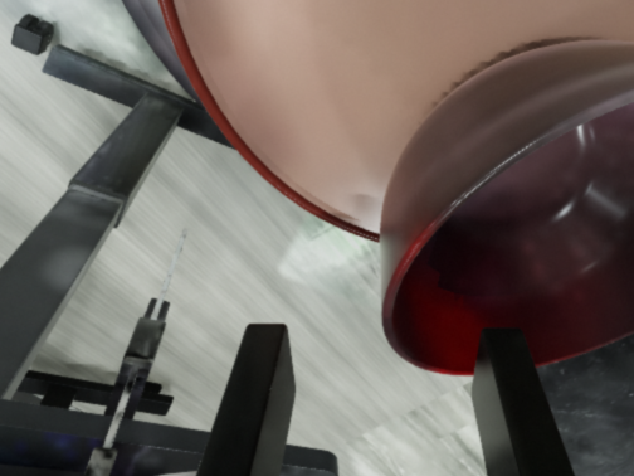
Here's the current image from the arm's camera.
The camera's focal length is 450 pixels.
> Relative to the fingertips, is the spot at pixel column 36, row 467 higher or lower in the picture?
lower
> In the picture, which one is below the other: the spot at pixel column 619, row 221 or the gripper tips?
the gripper tips
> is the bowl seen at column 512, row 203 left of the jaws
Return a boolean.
false
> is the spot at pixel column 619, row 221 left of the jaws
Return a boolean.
false
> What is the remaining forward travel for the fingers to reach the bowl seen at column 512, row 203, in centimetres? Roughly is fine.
about 7 cm
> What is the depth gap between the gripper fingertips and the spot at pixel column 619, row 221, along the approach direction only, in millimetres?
about 67 mm
